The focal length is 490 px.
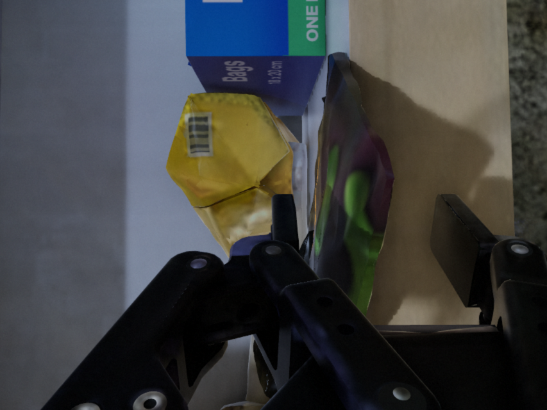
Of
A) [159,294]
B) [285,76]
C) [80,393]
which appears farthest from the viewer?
[285,76]

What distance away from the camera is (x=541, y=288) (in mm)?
100

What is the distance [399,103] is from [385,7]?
41 mm

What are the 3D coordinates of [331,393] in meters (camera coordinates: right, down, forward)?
(0.010, 0.032, 0.083)

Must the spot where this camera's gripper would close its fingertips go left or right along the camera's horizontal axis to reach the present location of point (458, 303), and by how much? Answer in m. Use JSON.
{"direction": "right", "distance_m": 0.045}

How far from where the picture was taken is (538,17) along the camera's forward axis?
1.617 feet

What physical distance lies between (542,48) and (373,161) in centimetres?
44.6

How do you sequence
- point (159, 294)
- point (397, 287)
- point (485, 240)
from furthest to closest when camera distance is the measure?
point (397, 287)
point (485, 240)
point (159, 294)

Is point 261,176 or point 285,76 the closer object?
point 285,76

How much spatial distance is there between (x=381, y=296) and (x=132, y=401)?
0.14 meters

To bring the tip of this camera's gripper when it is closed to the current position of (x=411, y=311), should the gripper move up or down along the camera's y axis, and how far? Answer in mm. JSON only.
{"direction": "down", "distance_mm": 40}

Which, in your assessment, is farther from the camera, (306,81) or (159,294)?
(306,81)

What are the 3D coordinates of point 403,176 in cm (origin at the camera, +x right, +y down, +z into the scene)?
(5.4, -1.2, 20.2)

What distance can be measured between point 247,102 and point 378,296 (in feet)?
0.66

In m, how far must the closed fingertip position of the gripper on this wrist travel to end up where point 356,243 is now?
0.02

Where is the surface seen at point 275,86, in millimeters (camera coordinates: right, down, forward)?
(1, -84, 348)

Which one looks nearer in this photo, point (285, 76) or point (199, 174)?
point (285, 76)

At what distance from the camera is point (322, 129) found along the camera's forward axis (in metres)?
0.20

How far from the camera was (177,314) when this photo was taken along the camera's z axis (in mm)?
101

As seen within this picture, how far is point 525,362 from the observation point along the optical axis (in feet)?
0.26

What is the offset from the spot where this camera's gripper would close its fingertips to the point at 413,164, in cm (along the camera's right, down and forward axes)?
(2.7, -2.0, 3.1)

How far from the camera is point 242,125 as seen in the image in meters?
0.35

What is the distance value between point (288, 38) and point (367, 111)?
0.325ft

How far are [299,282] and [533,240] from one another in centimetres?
44.8

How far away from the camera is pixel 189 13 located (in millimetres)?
278

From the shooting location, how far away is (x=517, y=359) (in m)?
0.08

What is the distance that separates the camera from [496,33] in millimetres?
206
